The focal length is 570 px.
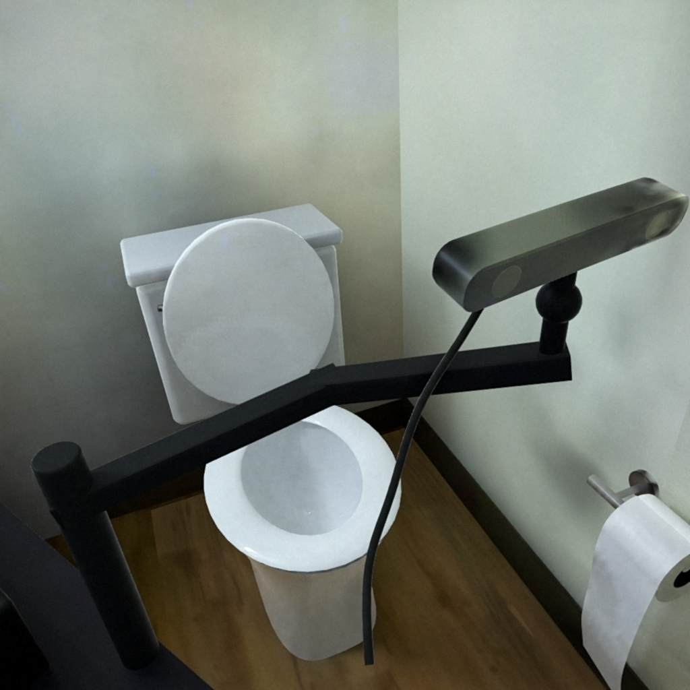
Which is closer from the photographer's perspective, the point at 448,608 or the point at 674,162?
the point at 674,162

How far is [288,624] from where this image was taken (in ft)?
3.881

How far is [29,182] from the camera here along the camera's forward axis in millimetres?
1127

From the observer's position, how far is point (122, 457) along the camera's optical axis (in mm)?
391

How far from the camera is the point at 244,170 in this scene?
127.3 centimetres

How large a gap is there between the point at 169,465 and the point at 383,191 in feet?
3.798

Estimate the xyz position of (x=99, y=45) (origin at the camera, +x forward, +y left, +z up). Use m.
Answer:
(1.065, 0.457, 0.557)

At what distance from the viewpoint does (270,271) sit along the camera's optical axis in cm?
115.3

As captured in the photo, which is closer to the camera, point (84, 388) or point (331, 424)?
point (331, 424)

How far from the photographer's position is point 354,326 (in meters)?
1.587

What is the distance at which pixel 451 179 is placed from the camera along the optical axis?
1.203 meters

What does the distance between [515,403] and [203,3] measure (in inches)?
39.41

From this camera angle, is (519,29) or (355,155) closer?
(519,29)

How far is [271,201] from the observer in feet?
4.359

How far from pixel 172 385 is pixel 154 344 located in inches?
4.06

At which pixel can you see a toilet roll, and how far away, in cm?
(622, 558), 80.5 cm

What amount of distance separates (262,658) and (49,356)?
0.817 m

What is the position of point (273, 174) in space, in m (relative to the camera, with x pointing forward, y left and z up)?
(1.301, 0.163, 0.388)
